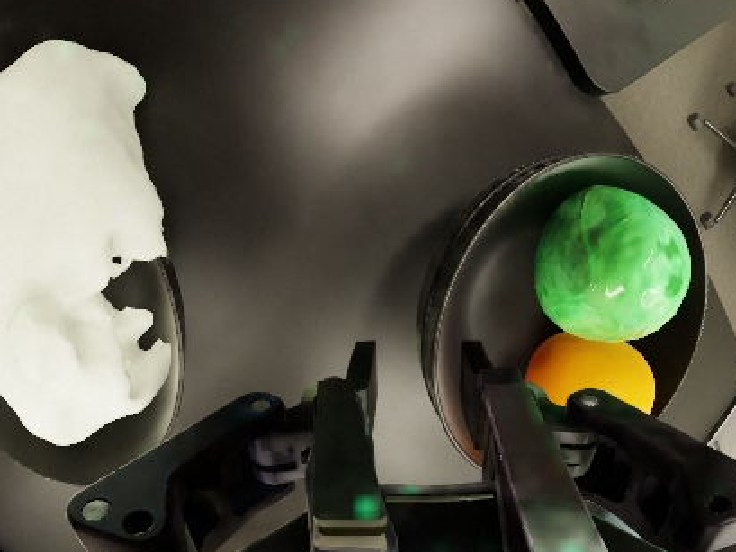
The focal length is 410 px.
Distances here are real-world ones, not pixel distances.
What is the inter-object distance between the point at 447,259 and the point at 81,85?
16.6 cm

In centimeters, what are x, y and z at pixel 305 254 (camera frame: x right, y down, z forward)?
(-3.4, -1.2, 21.8)

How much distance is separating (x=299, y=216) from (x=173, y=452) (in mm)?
156

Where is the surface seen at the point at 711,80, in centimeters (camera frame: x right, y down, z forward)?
(129.9, -76.6, 102.9)

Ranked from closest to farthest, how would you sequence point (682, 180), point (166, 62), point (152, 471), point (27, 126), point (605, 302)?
point (152, 471) → point (27, 126) → point (605, 302) → point (166, 62) → point (682, 180)

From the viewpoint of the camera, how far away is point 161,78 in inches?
7.24

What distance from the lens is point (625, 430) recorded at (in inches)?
2.86

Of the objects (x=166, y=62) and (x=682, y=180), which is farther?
(x=682, y=180)

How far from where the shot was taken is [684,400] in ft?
1.003

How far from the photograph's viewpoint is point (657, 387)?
0.197 meters

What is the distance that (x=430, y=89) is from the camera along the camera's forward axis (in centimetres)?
20.9

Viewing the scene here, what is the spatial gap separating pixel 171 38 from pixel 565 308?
24.6 centimetres

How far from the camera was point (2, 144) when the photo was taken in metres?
0.105

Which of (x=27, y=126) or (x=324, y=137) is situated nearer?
(x=27, y=126)

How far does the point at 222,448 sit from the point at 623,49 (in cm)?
29.4

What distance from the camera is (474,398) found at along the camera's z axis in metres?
0.112

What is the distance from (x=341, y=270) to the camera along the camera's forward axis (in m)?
0.223
